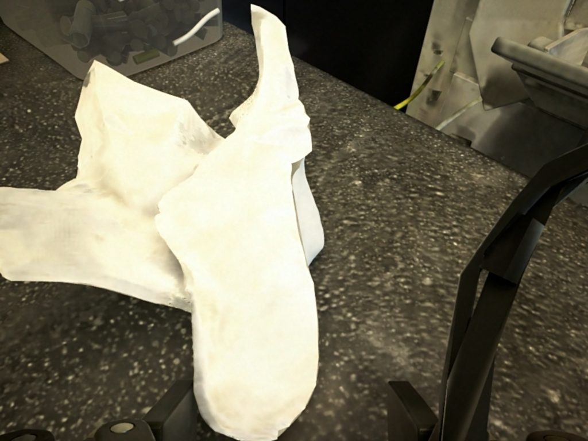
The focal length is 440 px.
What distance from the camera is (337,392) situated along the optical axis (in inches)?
7.46

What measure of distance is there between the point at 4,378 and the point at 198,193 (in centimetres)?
12.3

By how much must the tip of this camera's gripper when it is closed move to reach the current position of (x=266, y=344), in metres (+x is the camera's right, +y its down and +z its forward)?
(-0.009, -0.021, -0.002)

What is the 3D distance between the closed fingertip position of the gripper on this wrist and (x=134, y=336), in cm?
9.3

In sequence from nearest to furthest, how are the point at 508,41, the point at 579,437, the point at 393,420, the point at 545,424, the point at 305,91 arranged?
1. the point at 579,437
2. the point at 393,420
3. the point at 545,424
4. the point at 508,41
5. the point at 305,91

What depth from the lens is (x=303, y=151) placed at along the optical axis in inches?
7.73

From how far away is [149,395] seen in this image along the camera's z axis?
0.186 m

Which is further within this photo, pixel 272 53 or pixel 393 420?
pixel 272 53

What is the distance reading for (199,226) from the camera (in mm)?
151

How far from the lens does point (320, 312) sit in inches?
8.55

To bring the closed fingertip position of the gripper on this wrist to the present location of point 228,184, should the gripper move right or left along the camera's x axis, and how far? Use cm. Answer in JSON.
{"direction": "left", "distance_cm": 2.4}

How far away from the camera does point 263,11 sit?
0.195m

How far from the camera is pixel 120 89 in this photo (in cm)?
20.0

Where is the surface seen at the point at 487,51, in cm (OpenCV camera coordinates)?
(26.6, -23.1, 60.3)

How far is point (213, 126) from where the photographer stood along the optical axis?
325mm

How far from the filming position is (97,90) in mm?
195

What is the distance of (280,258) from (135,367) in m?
0.090

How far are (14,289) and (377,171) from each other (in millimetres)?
220

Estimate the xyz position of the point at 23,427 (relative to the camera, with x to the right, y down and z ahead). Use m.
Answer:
(-0.108, 0.083, 0.176)

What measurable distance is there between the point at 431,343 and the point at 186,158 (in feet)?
0.465

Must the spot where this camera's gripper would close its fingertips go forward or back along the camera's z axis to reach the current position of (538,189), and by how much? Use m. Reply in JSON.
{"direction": "back", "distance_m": 0.086}

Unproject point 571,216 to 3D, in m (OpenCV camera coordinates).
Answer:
(0.169, -0.002, 0.268)

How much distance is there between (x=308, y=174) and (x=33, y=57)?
0.939ft

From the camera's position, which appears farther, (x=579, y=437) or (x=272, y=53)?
(x=272, y=53)

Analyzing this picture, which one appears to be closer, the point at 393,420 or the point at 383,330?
the point at 393,420

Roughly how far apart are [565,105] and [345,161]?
1.002ft

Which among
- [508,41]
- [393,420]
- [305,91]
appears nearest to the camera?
[393,420]
